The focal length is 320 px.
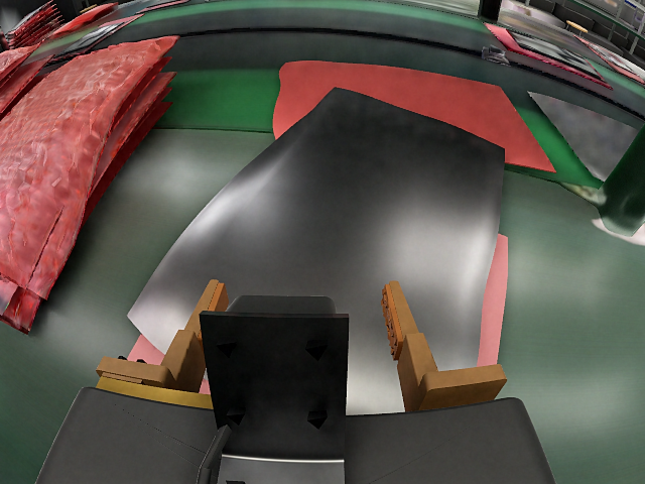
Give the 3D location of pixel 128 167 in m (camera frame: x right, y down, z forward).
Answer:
(-0.184, -0.070, 0.263)

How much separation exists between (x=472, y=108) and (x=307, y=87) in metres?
0.183

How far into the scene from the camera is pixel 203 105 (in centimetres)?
32.1

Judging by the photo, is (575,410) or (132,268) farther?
(132,268)

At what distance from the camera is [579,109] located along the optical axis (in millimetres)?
341

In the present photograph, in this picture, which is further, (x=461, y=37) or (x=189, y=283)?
(x=461, y=37)

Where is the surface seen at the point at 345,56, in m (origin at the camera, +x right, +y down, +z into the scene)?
(0.031, -0.252, 0.392)

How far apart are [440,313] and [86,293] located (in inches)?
9.30

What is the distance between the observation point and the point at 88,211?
22.8cm

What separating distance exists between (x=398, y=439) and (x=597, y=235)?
0.279m

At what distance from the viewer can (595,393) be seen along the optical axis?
0.142 meters

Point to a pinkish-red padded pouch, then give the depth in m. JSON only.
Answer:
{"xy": [94, 92], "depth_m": 0.215}

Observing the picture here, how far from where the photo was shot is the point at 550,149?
28.5 cm

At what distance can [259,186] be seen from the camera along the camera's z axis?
0.742 ft

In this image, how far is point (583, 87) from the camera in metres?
0.437

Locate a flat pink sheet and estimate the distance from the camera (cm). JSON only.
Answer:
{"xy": [490, 354], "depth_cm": 16.1}

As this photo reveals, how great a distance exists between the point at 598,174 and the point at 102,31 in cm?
114.4

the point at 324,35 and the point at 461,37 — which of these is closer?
the point at 324,35

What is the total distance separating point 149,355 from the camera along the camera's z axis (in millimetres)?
160
